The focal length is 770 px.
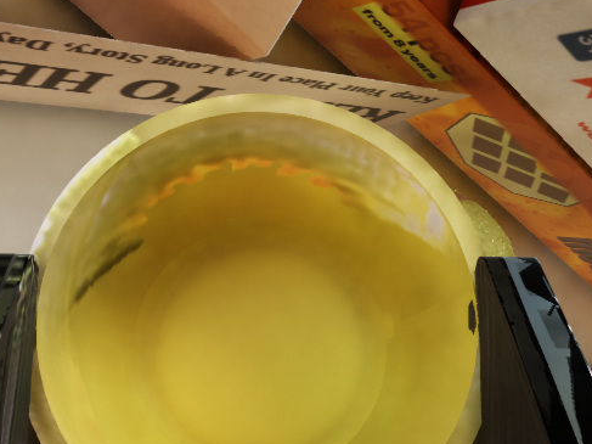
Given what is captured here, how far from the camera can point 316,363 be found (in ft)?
0.409

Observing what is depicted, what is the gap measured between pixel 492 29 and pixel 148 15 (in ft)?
0.277

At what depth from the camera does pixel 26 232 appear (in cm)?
19.3

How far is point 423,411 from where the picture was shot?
107 mm

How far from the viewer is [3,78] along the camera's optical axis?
0.564ft

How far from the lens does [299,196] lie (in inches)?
4.83

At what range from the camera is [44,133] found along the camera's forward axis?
0.195 meters

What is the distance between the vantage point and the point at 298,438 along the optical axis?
121 mm

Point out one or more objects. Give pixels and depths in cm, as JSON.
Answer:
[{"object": "bookmark", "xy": [16, 63], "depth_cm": 16.3}, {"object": "yellow container", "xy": [242, 318], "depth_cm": 12.6}]

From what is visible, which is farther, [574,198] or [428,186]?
[574,198]

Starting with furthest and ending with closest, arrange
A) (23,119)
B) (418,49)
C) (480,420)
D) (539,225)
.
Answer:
1. (539,225)
2. (418,49)
3. (23,119)
4. (480,420)

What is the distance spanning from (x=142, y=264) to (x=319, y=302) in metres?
0.030

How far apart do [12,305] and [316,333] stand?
0.182ft

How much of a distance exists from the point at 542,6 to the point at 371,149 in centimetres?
9.7

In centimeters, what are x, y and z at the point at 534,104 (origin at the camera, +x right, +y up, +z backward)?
(6.6, 3.3, -21.6)

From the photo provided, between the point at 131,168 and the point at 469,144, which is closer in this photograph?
the point at 131,168

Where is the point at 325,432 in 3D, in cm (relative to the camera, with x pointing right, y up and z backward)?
(0.5, -3.3, -12.1)

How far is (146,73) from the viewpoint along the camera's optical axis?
0.577ft
